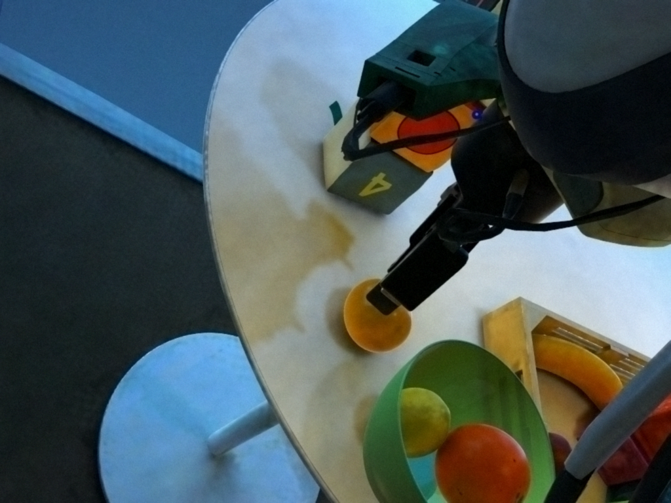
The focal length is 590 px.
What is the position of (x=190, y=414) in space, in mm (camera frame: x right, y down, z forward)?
(-367, 412, 1487)

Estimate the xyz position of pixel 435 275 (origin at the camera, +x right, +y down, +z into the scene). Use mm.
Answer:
(61, 14, 357)

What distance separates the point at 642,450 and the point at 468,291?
22.8 centimetres

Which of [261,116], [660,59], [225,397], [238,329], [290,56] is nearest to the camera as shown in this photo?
[660,59]

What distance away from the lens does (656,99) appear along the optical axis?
15.3 centimetres

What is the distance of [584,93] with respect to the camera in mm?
166

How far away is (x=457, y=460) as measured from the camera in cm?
43.1

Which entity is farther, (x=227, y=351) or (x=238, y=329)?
(x=227, y=351)

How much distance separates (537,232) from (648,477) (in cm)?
68.9

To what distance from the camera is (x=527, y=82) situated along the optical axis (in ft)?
0.605

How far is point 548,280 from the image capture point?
0.736m

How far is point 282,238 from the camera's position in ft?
1.731

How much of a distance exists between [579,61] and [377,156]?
1.249ft

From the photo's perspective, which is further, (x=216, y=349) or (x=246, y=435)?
(x=216, y=349)

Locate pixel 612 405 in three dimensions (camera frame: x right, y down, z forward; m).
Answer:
(0.060, 0.034, 0.128)

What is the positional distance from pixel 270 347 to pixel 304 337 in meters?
0.034

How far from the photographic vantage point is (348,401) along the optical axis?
0.483 meters

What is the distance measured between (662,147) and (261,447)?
1.518 meters

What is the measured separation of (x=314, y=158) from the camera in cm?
60.3

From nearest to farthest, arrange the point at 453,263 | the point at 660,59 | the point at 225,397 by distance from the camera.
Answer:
the point at 660,59 < the point at 453,263 < the point at 225,397

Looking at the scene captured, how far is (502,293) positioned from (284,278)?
0.945 ft

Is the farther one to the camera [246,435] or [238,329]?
[246,435]

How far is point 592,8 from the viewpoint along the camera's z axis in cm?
16.1
